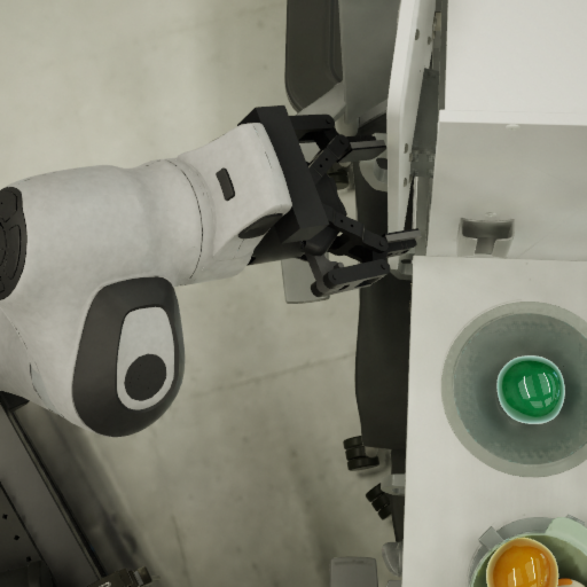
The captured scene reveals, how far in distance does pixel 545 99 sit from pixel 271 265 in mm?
1309

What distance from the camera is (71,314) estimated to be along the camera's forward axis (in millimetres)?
887

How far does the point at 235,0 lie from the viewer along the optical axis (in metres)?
2.351

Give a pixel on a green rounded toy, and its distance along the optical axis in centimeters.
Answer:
(519,382), 131.1 centimeters

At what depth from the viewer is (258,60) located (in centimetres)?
232.7

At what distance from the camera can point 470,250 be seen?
1.237m

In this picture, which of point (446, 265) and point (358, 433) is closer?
point (446, 265)

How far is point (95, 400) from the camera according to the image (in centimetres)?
89.9

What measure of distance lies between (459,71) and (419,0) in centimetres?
6.7

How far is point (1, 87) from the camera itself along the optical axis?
2352 mm

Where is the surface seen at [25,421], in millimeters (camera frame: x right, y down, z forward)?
(-428, 204, 2235)

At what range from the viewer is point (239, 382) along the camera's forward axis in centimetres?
222.1

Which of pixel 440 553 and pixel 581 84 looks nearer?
pixel 581 84

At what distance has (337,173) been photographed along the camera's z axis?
2240 millimetres

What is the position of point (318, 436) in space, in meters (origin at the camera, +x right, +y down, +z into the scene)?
(0.039, 0.224, 2.195)

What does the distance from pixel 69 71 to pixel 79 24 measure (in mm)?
85

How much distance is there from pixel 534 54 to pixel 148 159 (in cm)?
139.5

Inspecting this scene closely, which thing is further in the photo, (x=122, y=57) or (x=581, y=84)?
(x=122, y=57)
